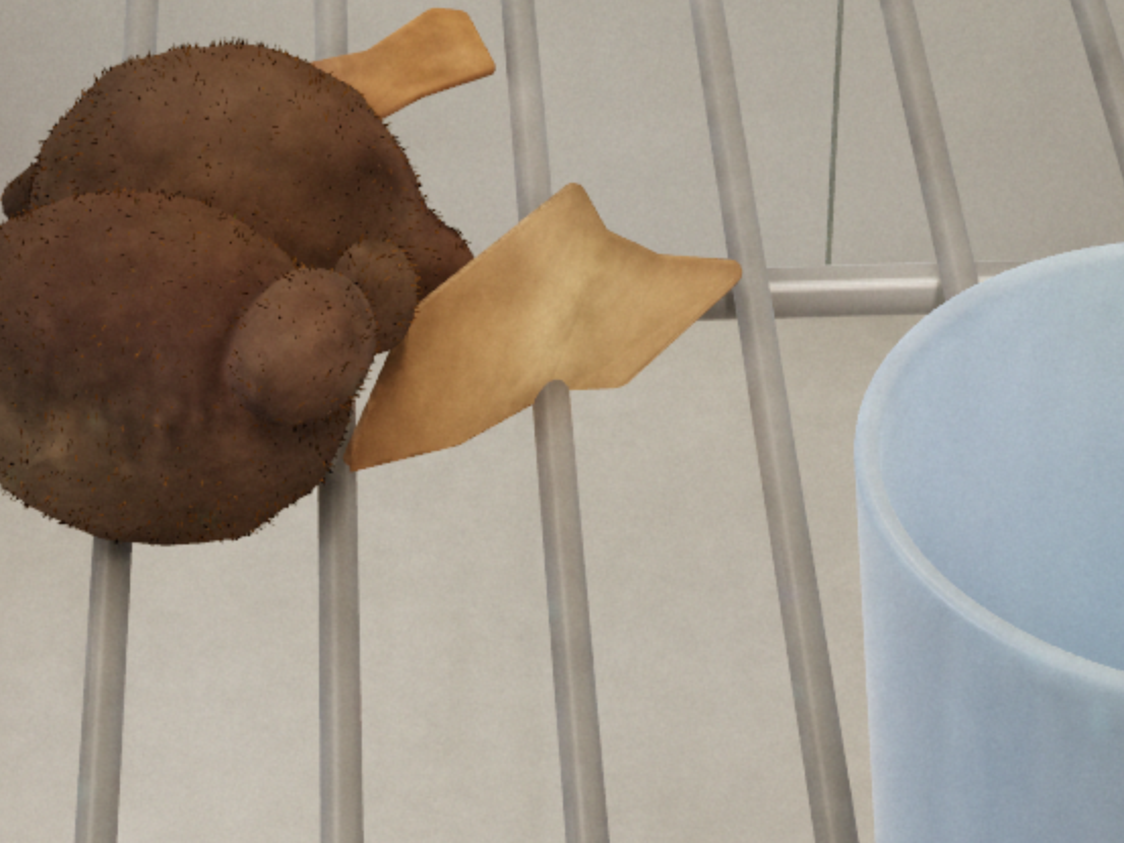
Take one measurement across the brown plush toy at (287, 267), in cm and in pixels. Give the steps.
Real size: about 4.2 cm
Opposite edges: (199, 47), (367, 468)
Apparent size = sqrt((367 - 199)^2 + (468 - 47)^2) = 453 px
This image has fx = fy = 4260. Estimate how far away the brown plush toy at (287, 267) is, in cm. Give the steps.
Depth = focal length * real size / apparent size = 4260 * 4.2 / 453 = 39.5 cm
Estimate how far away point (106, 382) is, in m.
0.36
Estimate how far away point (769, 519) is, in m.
0.38
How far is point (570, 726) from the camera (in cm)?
35.5
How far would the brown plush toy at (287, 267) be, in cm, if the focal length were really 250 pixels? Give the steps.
Depth = focal length * real size / apparent size = 250 * 4.2 / 453 = 2.3 cm
